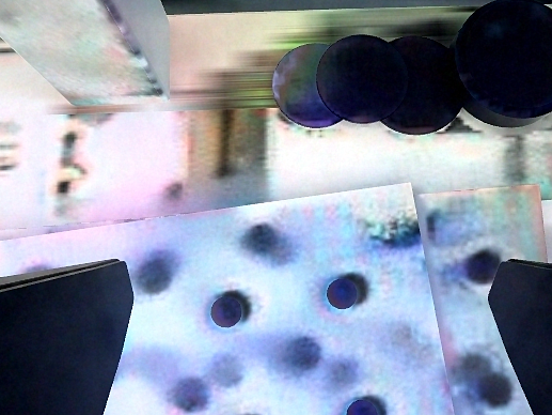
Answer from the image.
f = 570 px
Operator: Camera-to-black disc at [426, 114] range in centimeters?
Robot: 27.2
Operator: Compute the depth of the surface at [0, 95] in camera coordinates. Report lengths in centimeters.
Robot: 27.5
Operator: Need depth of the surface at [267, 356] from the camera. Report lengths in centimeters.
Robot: 24.6
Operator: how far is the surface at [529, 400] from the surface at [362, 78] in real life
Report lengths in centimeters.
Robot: 19.5
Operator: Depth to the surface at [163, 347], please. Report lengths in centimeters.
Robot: 24.4
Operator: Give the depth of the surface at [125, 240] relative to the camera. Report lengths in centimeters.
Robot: 25.0
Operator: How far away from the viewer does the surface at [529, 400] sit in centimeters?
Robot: 10.2
